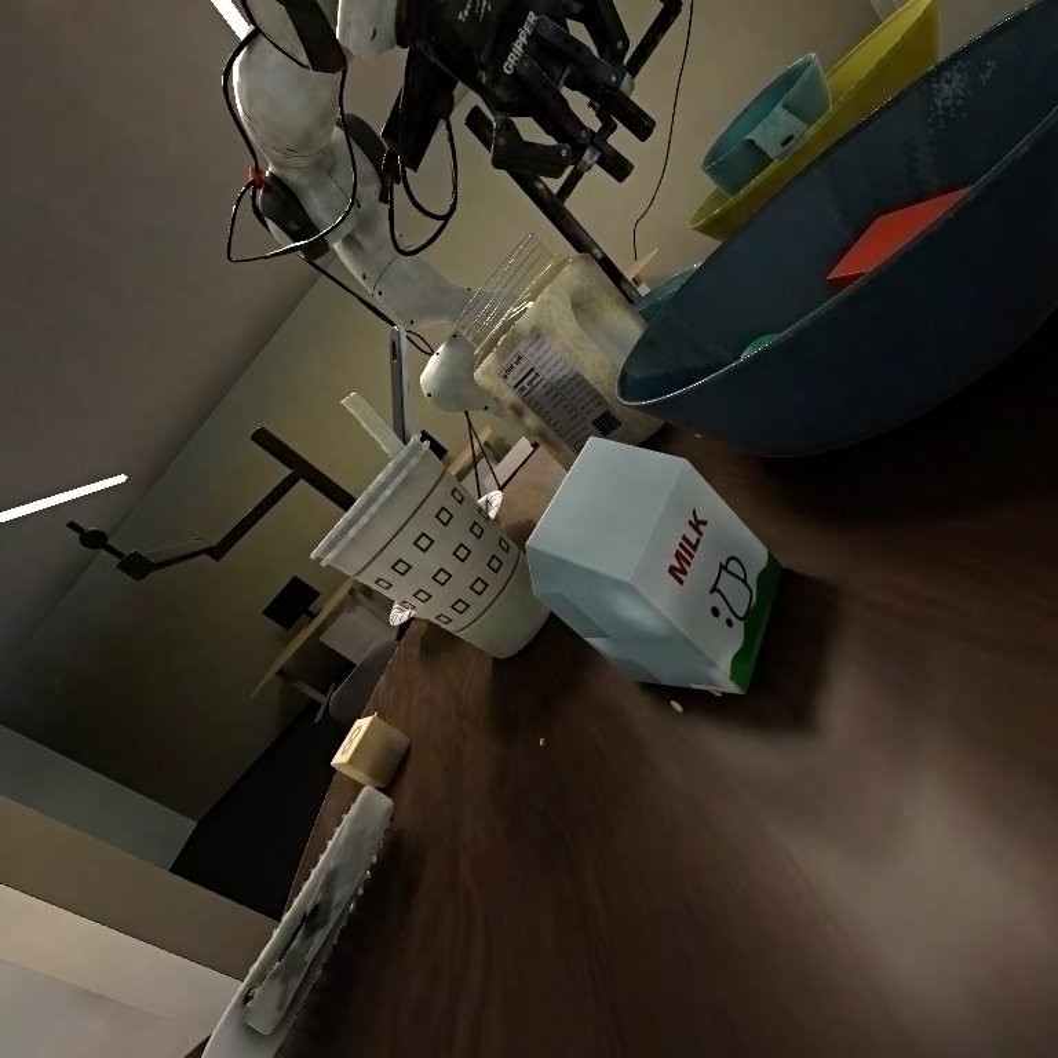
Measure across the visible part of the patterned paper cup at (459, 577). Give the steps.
Actual span ≈ 11.4 cm
Edges: (374, 503), (531, 639)
Span in the image = √((531 - 374)² + (639 - 503)²) = 208 px
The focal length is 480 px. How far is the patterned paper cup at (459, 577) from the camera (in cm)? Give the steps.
Depth = focal length · actual span / span in the image = 480 · 11.4 / 208 = 26.3 cm
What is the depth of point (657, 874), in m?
0.129
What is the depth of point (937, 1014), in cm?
7.8
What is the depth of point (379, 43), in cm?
30.7
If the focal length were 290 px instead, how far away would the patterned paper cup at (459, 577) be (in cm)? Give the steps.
Depth = focal length · actual span / span in the image = 290 · 11.4 / 208 = 15.9 cm
